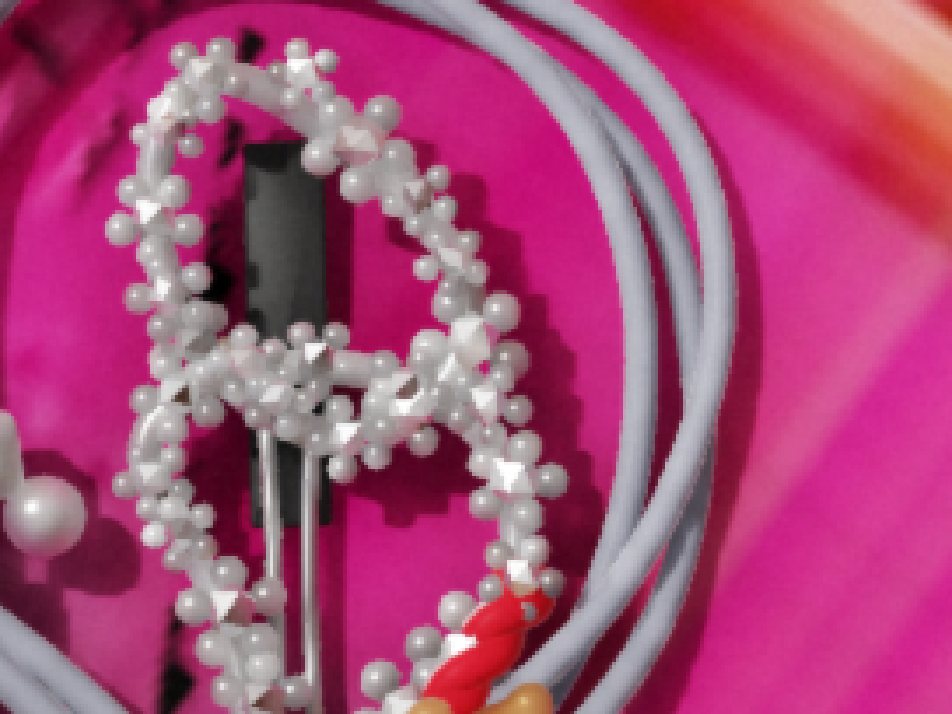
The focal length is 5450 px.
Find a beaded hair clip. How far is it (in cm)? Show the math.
Position in the image: (285, 246)
Opposite edges: (129, 464), (496, 340)
Apparent span = √((496 - 129)² + (464 - 340)²) = 387 px
Actual span ≈ 2.2 cm
Depth = focal length × actual span / apparent span = 5450 × 2.2 / 387 = 31.0 cm
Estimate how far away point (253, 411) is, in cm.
30.3
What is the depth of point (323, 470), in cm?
30.7
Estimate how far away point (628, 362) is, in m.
0.308
